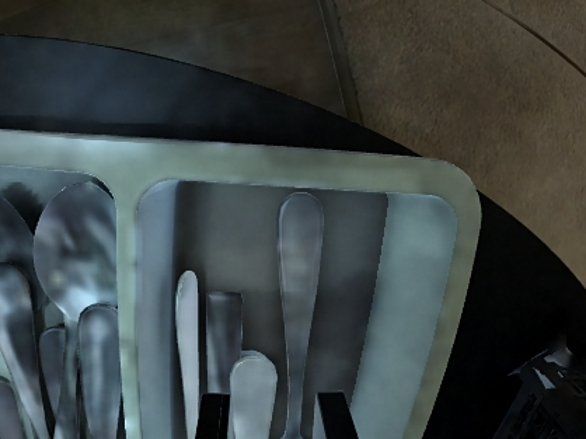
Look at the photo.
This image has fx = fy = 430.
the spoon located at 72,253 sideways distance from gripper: 71 mm to the left.
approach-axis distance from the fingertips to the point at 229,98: 61 mm.
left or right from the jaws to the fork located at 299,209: Right.
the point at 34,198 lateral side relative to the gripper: Left.
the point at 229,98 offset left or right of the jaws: 13 mm to the left.
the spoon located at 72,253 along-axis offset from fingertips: 54 mm.
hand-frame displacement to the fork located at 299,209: 11 mm to the right; 44 mm up; 58 mm forward.
